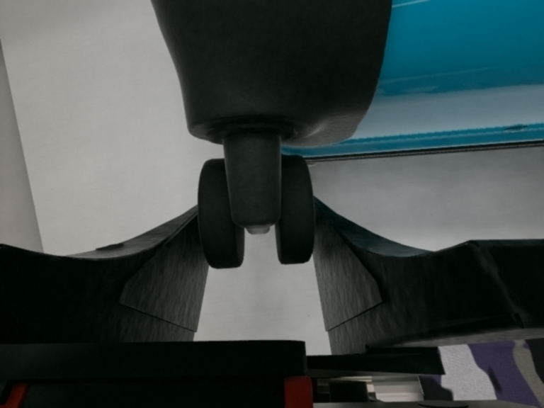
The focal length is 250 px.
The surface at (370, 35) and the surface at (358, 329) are 79 mm apart.
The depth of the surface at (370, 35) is 59 mm.
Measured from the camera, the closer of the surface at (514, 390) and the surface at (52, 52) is the surface at (514, 390).
